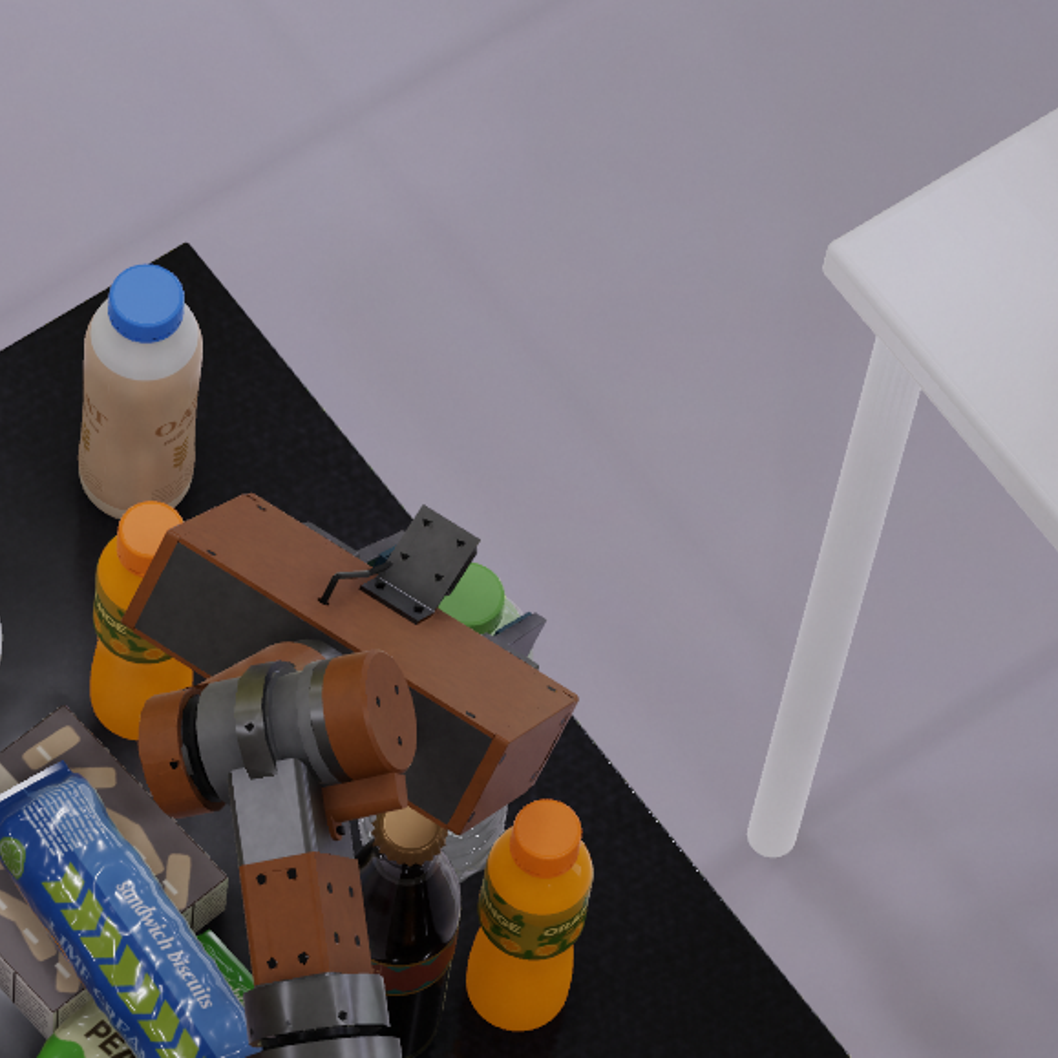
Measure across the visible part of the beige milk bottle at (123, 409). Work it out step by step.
Real span ≈ 5.0 cm
Edge pixels: (82, 407), (195, 413)
Span in the image = sqrt((195 - 82)^2 + (413 - 407)^2) = 113 px
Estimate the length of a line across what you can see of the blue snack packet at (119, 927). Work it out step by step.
Real span ≈ 5.1 cm
Edge pixels: (69, 963), (167, 895)
Span in the image = sqrt((167 - 69)^2 + (963 - 895)^2) = 119 px
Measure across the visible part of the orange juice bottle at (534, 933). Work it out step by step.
Real span ≈ 4.1 cm
Edge pixels: (479, 921), (575, 942)
Span in the image = sqrt((575 - 479)^2 + (942 - 921)^2) = 98 px
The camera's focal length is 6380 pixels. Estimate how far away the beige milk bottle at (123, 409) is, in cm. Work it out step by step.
Distance from the camera = focal length * real span / span in the image = 6380 * 5.0 / 113 = 282.3 cm
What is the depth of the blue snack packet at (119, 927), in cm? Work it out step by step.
Distance from the camera = focal length * real span / span in the image = 6380 * 5.1 / 119 = 273.4 cm
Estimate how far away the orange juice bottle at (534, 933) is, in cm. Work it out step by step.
Distance from the camera = focal length * real span / span in the image = 6380 * 4.1 / 98 = 266.9 cm
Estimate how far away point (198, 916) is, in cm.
276.8
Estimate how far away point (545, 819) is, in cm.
263.8
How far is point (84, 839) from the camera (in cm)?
272.5
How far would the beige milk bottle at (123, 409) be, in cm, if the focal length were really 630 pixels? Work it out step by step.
Distance from the camera = focal length * real span / span in the image = 630 * 5.0 / 113 = 27.9 cm
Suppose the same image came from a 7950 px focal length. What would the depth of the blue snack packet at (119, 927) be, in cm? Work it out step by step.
Distance from the camera = focal length * real span / span in the image = 7950 * 5.1 / 119 = 340.7 cm
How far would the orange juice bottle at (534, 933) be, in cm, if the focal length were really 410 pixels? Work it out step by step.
Distance from the camera = focal length * real span / span in the image = 410 * 4.1 / 98 = 17.2 cm
